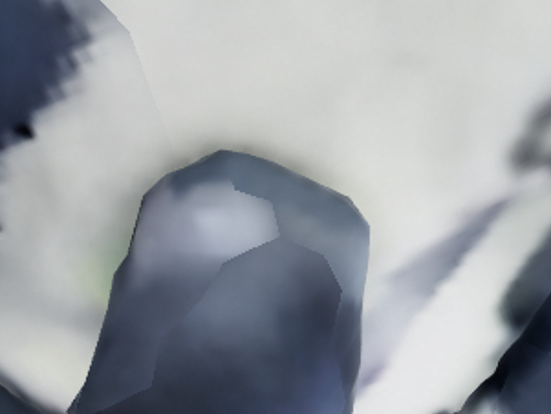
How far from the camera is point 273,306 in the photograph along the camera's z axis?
96 mm

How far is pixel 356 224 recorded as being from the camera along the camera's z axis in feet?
0.347

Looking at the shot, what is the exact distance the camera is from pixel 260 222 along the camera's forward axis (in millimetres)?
101

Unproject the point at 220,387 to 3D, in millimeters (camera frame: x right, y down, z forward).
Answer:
(-8, 27, 94)

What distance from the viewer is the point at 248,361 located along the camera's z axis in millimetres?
95

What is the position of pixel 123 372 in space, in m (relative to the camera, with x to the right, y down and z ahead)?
(-0.022, 0.024, 0.092)

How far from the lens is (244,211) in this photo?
0.332 ft

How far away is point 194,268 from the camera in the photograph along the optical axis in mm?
98

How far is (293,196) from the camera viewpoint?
0.345 feet

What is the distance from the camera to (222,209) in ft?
0.332

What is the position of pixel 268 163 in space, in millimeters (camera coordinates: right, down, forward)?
(-1, -8, 110)

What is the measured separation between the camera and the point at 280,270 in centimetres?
9.8
